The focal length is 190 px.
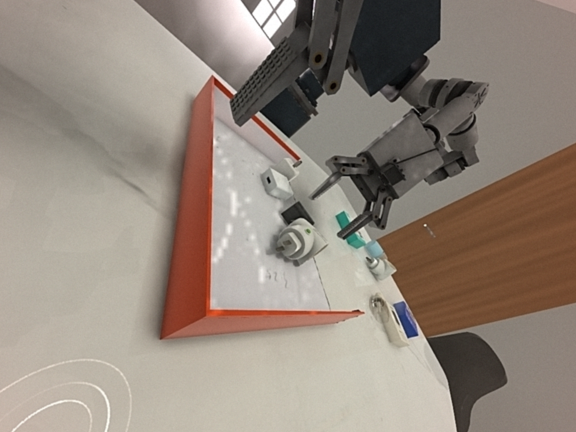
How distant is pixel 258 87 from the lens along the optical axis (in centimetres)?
11.9

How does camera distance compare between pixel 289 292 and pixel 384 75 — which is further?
pixel 384 75

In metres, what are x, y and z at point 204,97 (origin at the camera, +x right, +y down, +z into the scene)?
(-0.110, -0.155, 0.254)

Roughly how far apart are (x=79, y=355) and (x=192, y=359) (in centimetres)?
5.5

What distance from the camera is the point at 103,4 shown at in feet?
0.799

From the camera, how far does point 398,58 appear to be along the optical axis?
56.7cm

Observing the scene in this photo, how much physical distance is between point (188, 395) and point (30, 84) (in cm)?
22.6

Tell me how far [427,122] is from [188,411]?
0.436 meters

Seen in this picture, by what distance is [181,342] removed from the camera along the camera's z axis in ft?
0.399

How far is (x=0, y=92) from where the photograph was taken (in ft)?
0.382

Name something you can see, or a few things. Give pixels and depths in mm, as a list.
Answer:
- white charger (276, 182): 305 mm
- white repellent heater (380, 268): 545 mm
- clear repellent liquid bottle (381, 318): 388 mm

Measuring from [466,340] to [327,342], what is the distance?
1.295 metres

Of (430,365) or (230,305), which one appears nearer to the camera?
(230,305)

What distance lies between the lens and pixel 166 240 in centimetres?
14.8

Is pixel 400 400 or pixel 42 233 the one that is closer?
pixel 42 233

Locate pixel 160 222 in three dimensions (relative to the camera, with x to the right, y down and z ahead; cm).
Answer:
(-10.0, 0.5, 15.1)

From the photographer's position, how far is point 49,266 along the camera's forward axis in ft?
0.314

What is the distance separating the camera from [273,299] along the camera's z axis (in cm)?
20.0
